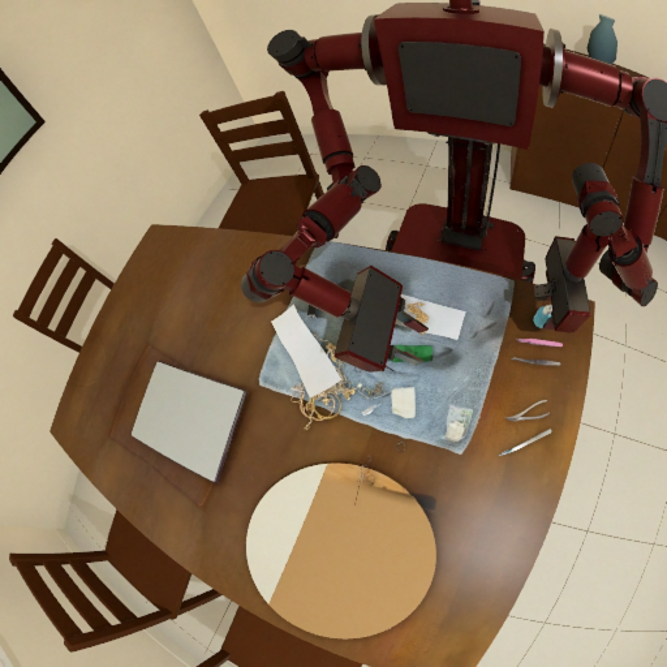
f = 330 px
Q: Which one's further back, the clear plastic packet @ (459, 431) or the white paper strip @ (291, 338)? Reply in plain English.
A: The white paper strip sits farther back.
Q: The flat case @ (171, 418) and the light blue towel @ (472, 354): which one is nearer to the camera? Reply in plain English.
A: The light blue towel is closer.
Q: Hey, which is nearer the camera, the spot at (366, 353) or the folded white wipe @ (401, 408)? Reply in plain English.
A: The spot at (366, 353) is nearer.
